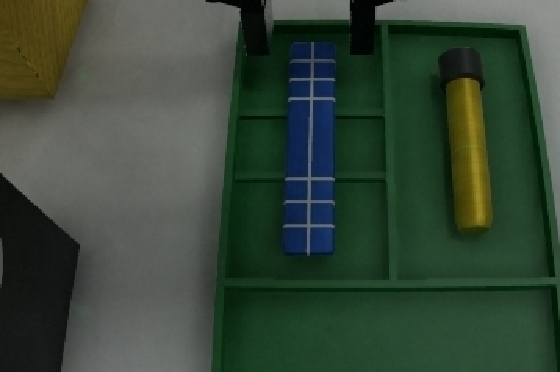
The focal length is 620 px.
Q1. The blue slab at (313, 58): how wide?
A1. 1.6cm.

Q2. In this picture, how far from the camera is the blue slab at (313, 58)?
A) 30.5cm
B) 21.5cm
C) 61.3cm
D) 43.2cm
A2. B)

